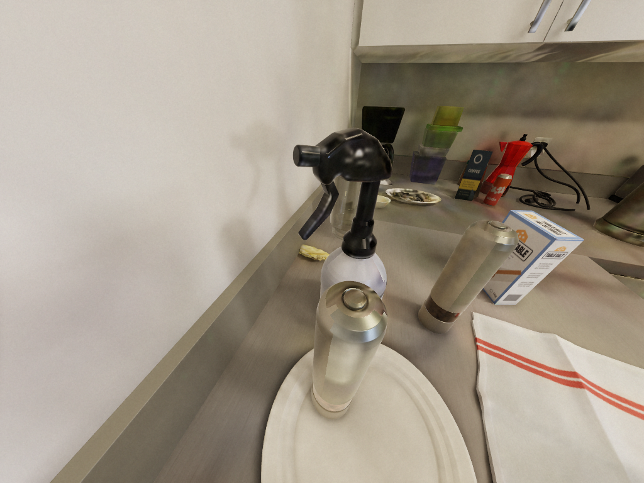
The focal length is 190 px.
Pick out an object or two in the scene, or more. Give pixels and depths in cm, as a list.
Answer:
- coffee pot (507, 167): 82.3 cm
- grinder (480, 260): 24.0 cm

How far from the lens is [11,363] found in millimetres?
110

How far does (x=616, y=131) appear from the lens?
0.796 meters

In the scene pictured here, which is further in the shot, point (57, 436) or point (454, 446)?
point (454, 446)

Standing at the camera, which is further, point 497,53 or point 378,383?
point 497,53

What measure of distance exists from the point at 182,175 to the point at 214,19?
0.154 meters

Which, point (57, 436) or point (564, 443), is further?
point (564, 443)

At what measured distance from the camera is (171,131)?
0.547 ft

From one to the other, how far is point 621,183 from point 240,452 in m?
1.675

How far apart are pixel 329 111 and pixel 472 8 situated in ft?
1.567

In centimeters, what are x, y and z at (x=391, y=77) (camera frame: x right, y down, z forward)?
(33.2, -78.2, 90.4)

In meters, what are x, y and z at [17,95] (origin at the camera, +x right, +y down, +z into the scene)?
(-0.153, -0.073, 0.095)

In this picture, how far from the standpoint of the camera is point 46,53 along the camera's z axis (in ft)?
0.331

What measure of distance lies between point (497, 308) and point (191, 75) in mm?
597

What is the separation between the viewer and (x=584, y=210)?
0.791m

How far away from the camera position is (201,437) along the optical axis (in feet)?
0.740

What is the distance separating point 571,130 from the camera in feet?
2.727

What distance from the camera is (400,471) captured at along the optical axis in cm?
20.7
